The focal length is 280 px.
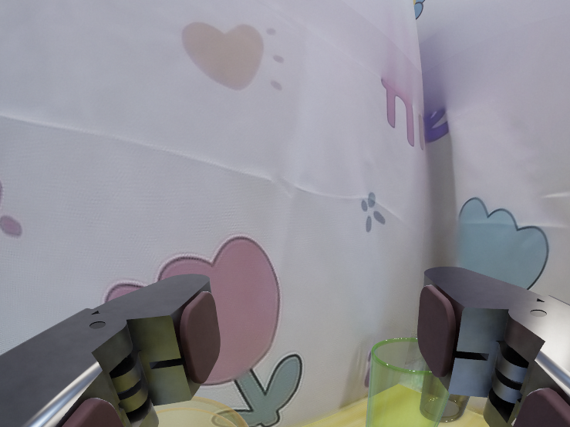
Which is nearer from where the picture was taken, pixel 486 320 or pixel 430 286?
pixel 486 320

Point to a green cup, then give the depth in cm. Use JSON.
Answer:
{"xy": [411, 398], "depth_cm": 16.7}

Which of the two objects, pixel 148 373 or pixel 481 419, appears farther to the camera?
pixel 481 419

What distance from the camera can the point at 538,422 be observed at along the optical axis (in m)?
0.023

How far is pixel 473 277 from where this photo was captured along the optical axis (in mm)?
87

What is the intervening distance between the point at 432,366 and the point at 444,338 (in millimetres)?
17

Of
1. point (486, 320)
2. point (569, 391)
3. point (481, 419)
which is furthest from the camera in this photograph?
point (481, 419)

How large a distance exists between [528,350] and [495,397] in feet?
0.084

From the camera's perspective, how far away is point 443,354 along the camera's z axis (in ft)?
0.227

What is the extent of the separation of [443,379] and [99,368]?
9.8 cm

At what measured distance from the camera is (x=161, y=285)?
102 millimetres

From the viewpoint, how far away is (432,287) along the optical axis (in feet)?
0.287

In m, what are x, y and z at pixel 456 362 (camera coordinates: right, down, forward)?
(0.051, 0.047, 0.065)

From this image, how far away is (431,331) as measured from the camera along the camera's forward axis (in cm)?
8.2

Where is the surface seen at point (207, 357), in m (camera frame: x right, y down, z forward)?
(-0.030, 0.052, 0.090)

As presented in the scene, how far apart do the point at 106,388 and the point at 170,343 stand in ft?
0.108

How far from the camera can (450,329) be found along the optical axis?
0.068 m

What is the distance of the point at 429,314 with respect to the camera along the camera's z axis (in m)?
0.086
